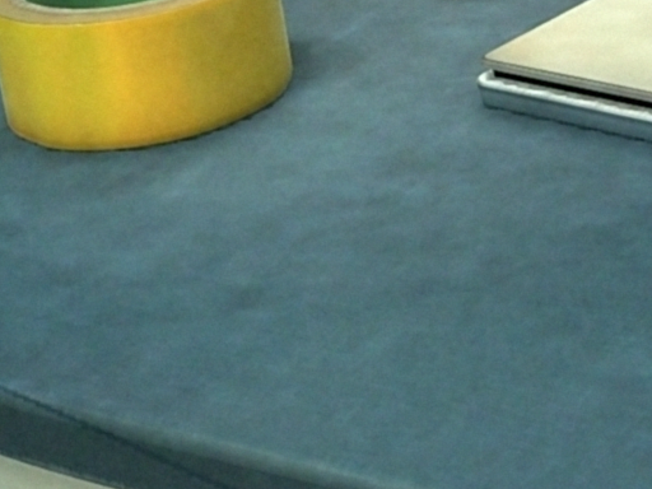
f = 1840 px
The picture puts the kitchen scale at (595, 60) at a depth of 60 cm.
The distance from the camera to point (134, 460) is 48 cm.
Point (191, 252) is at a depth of 56 cm.
